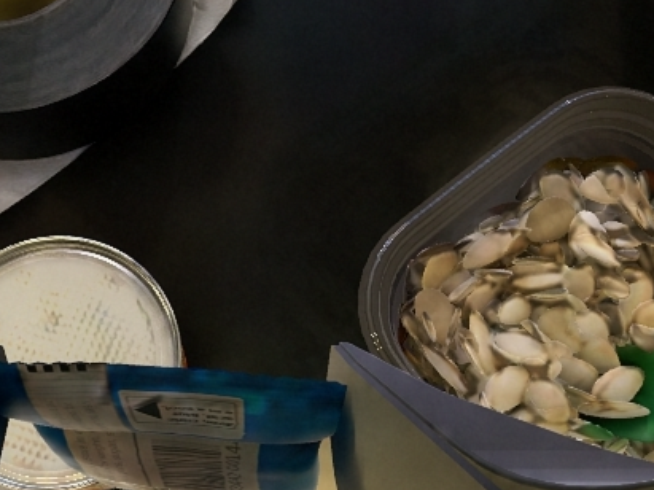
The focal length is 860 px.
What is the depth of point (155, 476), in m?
0.140
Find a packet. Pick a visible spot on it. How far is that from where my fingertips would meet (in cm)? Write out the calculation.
Where the fingertips would meet: pixel (161, 364), depth: about 13.0 cm
Packet: pixel (185, 411), depth: about 12.0 cm
Ahead = object depth - fingertip depth = 12.0 - 13.0 = -1.0 cm
Right of the fingertips: about 0.4 cm
Down from the fingertips: about 0.5 cm
Total distance = sqrt(ahead^2 + right^2 + down^2) = sqrt((-1.0)^2 + 0.4^2 + 0.5^2) = 1.2 cm
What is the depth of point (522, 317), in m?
0.299
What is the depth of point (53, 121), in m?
0.342
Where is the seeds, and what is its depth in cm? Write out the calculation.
Position in the image: (576, 392)
Edges: (587, 415), (597, 335)
Size in pixels = sqrt((597 - 587)^2 + (415 - 335)^2) = 81 px
Real size: about 2.7 cm
Depth = focal length * real size / size in pixels = 860 * 2.7 / 81 = 28.7 cm
